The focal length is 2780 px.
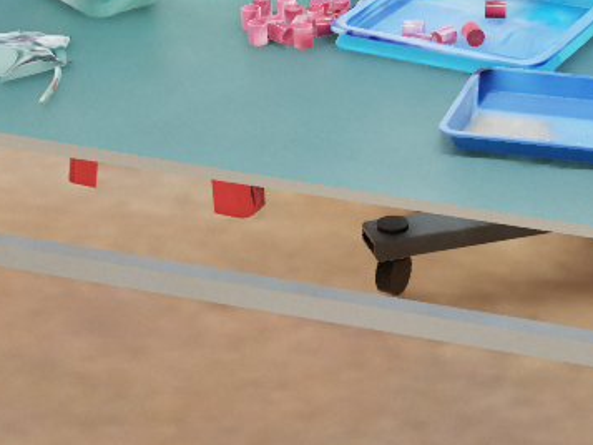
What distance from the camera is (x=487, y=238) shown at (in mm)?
4760

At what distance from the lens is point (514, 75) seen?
3768mm

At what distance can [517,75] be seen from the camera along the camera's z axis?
376.6 cm

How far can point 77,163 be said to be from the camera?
5259 mm

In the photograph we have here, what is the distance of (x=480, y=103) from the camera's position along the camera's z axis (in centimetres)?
374.3

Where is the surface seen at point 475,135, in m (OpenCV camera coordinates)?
(0.232, -0.113, 3.586)

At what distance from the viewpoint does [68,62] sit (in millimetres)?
3904

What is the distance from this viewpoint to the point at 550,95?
3755 millimetres

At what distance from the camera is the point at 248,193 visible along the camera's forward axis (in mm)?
5110

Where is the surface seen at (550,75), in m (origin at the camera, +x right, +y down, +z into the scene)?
(0.344, -0.199, 3.752)

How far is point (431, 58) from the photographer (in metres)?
3.864
